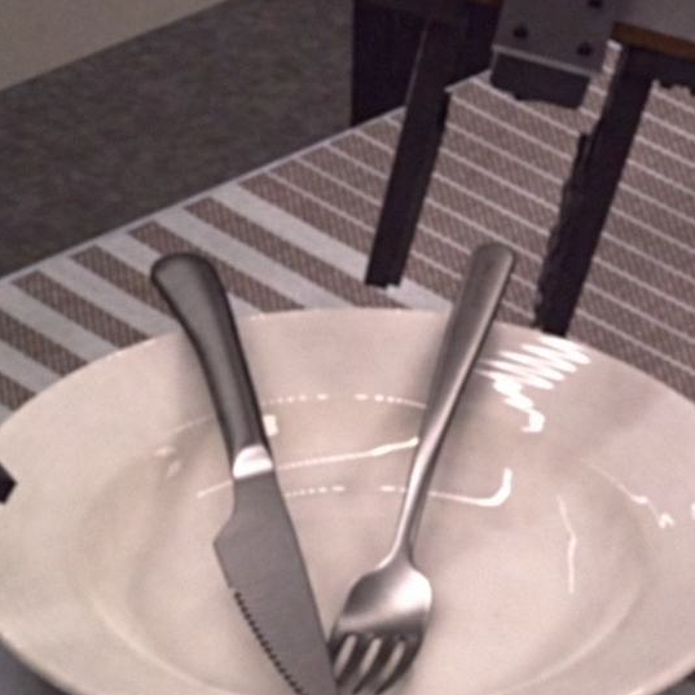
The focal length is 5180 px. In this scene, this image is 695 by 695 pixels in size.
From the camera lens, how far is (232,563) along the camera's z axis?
4.316 ft

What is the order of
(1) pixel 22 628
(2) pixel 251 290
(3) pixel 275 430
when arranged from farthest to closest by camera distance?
(2) pixel 251 290 → (3) pixel 275 430 → (1) pixel 22 628

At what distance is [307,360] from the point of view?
55.51 inches

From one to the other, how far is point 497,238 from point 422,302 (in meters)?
0.044

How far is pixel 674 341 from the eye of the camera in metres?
1.488

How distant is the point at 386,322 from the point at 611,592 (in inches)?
4.71

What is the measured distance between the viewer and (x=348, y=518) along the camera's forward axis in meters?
1.381

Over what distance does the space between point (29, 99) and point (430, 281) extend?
1528 mm

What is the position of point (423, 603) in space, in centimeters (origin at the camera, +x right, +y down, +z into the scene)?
(2.0, 6.6, 133.7)

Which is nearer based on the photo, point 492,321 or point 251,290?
point 492,321

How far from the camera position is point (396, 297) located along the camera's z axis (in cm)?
150.6

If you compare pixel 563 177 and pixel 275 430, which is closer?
pixel 275 430

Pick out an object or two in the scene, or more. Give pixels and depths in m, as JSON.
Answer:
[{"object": "silver fork", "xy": [368, 612], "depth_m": 1.337}, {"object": "silver steak knife", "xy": [269, 581], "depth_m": 1.307}]

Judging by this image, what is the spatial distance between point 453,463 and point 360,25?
1.357 m

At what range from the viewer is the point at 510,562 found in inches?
53.70

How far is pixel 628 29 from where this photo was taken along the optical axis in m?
1.279

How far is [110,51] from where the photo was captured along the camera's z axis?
307.7 centimetres

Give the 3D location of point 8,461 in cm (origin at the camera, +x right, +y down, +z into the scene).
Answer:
(-8.9, 3.0, 135.9)
